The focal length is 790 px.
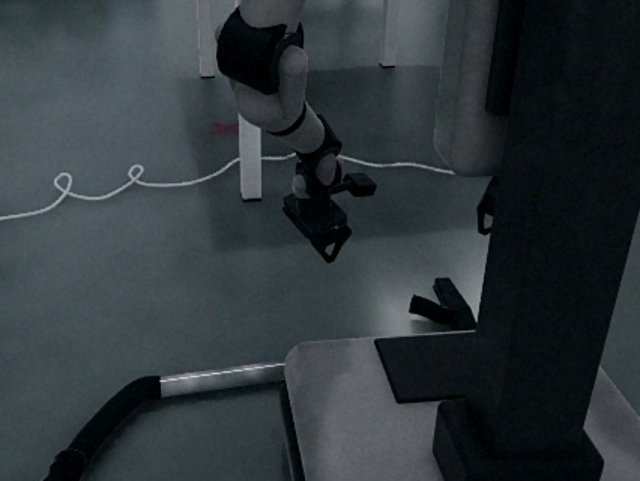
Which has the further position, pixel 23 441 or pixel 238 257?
pixel 238 257

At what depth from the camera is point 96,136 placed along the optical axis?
2.517 meters

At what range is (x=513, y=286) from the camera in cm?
79.2

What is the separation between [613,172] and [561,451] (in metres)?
0.337

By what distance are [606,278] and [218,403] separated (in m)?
0.793

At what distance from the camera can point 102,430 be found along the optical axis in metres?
1.255

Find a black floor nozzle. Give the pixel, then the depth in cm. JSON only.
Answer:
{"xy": [449, 307], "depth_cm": 161.9}

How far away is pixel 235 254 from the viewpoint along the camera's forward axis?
1.853 m

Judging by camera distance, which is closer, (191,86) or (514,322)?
(514,322)

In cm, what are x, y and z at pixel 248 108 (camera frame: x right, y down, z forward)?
(-8.4, -15.3, 92.3)

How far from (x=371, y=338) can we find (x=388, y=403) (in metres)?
0.157

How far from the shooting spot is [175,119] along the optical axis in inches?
104.89

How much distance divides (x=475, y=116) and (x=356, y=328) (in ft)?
2.736

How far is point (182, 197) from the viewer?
6.967 ft

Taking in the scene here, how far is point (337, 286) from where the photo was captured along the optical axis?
173.9 cm

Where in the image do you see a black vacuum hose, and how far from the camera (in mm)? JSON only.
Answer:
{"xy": [68, 472], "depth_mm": 1142}

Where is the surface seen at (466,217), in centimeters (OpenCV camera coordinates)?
(37.5, -5.9, 205.4)

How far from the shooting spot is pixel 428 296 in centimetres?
171.0

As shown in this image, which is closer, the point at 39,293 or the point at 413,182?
the point at 39,293
